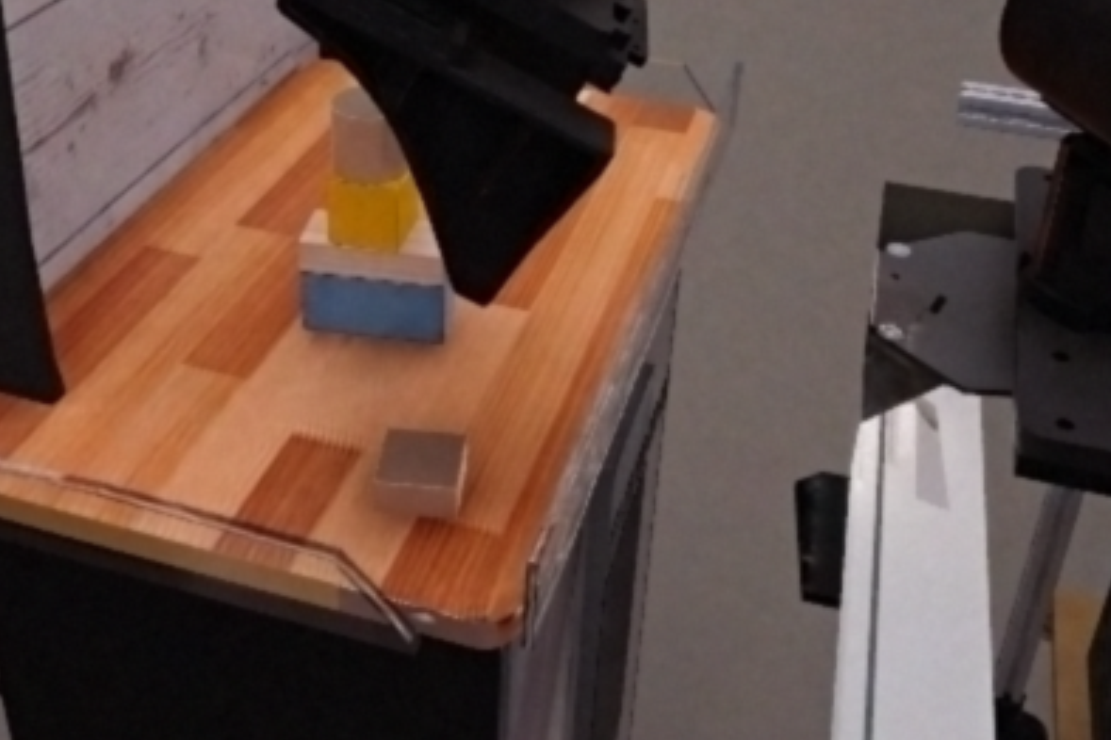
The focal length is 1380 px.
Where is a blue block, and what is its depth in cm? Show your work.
Position in the image: (346, 297)
Opposite edges: (299, 304), (455, 311)
Span in pixels = sqrt((455 - 299)**2 + (311 - 304)**2) = 156 px
Actual span ~ 6.4 cm
Distance = focal length * actual span / span in pixels = 1380 * 6.4 / 156 = 56.6 cm
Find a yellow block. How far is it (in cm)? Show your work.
Position in the image: (394, 218)
Opposite edges: (328, 214), (417, 211)
Span in pixels = sqrt((417 - 328)**2 + (214 - 211)**2) = 89 px
Actual span ~ 3.7 cm
Distance = focal length * actual span / span in pixels = 1380 * 3.7 / 89 = 57.4 cm
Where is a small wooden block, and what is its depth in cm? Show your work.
Position in the image: (431, 475)
Opposite edges: (376, 469), (463, 476)
Span in pixels = sqrt((463 - 376)**2 + (476 - 469)**2) = 87 px
Actual span ~ 3.0 cm
Distance = focal length * actual span / span in pixels = 1380 * 3.0 / 87 = 47.6 cm
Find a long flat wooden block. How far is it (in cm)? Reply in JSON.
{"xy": [405, 266], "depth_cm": 55.0}
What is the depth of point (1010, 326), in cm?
53.0
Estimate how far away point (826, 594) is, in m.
0.465
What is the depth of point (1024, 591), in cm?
94.3
